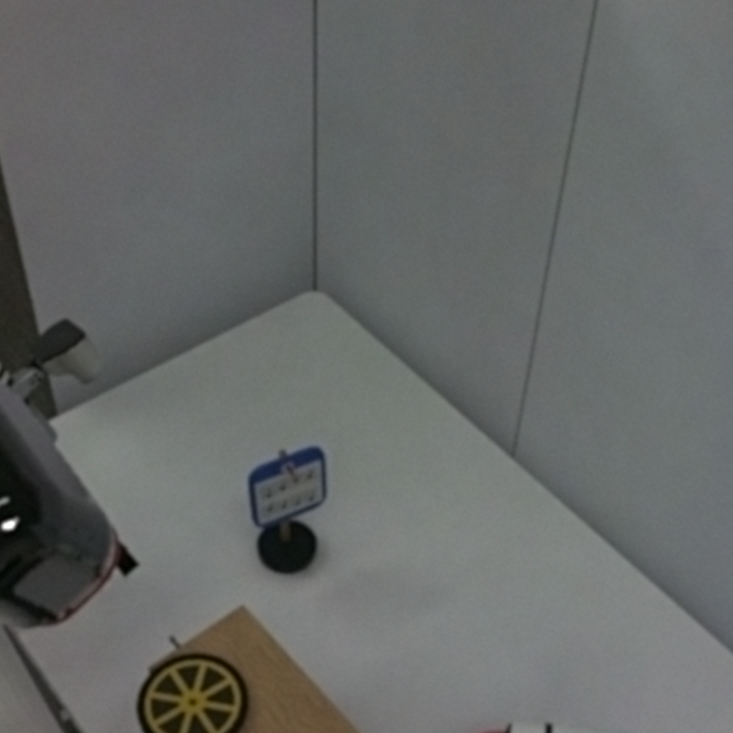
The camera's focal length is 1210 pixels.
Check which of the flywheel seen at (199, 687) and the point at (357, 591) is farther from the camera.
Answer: The point at (357, 591).
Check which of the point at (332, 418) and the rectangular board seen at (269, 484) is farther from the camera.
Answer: The point at (332, 418).
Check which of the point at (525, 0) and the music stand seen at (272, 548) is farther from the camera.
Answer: The music stand seen at (272, 548).
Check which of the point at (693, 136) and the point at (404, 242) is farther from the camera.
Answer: The point at (404, 242).
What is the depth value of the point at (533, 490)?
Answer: ~1.46 m.
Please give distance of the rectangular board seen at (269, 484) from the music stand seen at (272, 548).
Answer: ~0.13 m.
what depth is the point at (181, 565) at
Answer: ~1.37 m.
